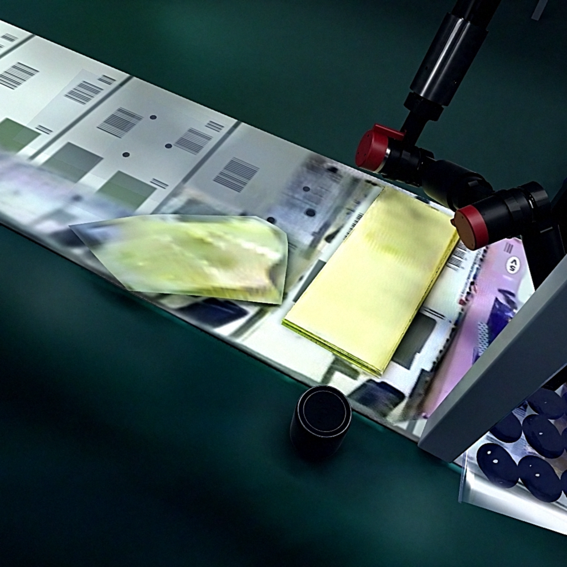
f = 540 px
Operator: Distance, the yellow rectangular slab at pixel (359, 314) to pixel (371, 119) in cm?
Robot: 164.3 cm
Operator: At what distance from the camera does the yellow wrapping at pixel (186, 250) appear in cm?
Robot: 84.1 cm
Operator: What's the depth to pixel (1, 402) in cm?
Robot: 70.8 cm
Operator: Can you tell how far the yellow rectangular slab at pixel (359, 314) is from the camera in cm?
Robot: 80.4 cm
